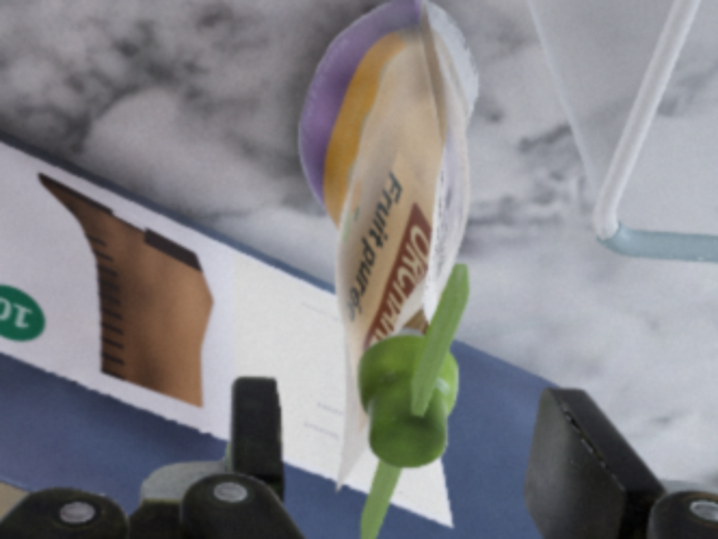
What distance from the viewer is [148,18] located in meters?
0.258

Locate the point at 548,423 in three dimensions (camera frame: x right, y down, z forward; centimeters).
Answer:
(2.9, 2.5, 16.7)

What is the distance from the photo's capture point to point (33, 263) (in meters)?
0.237

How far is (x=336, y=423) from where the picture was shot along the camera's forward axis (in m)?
0.259

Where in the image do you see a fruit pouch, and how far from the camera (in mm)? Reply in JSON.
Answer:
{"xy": [379, 156], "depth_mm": 215}

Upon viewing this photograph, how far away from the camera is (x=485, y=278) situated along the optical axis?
0.318 m

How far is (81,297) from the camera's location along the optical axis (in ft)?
0.781

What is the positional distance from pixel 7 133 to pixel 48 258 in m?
0.051

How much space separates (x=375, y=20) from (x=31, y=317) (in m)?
0.105

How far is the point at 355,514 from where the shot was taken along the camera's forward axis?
0.785 ft

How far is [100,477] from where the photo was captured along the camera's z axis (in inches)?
7.96

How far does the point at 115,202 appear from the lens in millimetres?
276

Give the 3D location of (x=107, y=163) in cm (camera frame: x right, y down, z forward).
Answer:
(-7.2, -3.0, 28.2)
